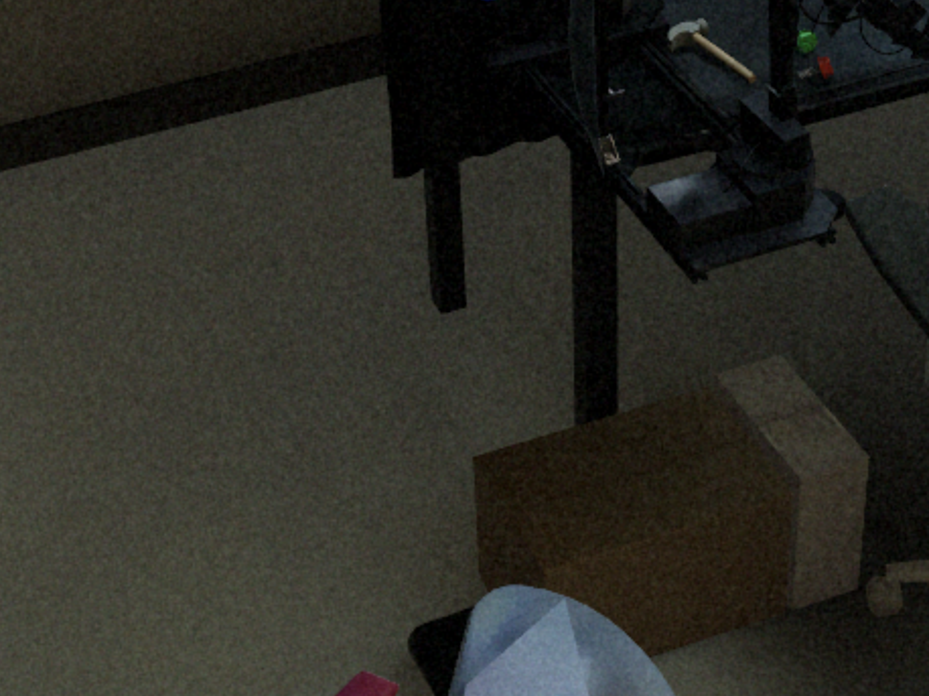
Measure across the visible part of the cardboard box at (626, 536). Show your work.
Real span ≈ 48.0 cm
Edge pixels: (482, 580), (790, 488)
Span in pixels = √((790 - 482)² + (580 - 488)²) = 321 px
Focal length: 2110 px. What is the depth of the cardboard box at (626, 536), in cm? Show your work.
Depth = focal length · real span / span in pixels = 2110 · 48.0 / 321 = 315.5 cm
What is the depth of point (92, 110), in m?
4.241
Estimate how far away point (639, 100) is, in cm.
287.6
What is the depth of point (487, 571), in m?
3.137
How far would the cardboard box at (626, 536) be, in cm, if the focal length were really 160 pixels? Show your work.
Depth = focal length · real span / span in pixels = 160 · 48.0 / 321 = 23.9 cm
